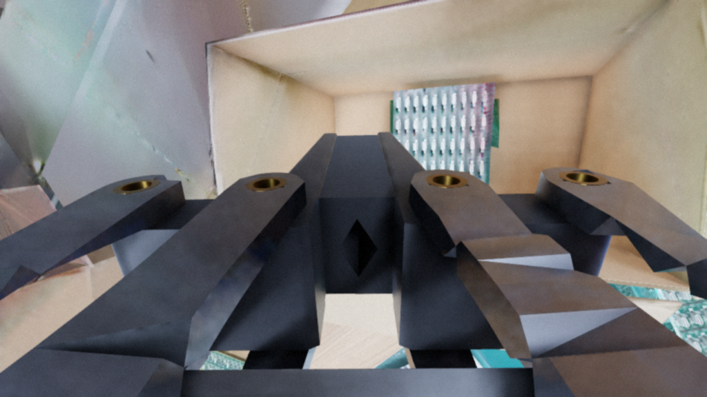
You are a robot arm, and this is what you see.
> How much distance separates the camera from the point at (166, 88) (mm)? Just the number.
439
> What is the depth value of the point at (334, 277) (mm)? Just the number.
63
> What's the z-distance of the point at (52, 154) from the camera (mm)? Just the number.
560
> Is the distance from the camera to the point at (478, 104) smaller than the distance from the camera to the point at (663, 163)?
No.
